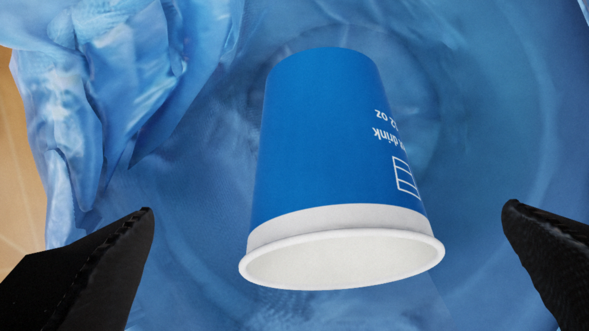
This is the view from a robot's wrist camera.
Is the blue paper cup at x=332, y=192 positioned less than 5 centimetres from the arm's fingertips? no
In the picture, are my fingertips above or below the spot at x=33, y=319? In the picture, the fingertips are above the spot at x=33, y=319.
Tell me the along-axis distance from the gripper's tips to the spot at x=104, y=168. 9.4 centimetres along the approach axis.
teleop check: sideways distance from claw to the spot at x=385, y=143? Best guess: 3.2 centimetres to the right.
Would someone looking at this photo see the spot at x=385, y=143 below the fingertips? No.
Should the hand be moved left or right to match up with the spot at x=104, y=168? Hmm, left.
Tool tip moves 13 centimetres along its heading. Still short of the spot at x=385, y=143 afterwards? no
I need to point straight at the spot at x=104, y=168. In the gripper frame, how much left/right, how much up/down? The sideways and vertical offset from the gripper's axis to the spot at x=104, y=168 is 8.9 centimetres to the left and 2.3 centimetres down.
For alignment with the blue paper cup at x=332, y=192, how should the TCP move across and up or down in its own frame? You'd move 0.7 centimetres to the right and 2.2 centimetres down.
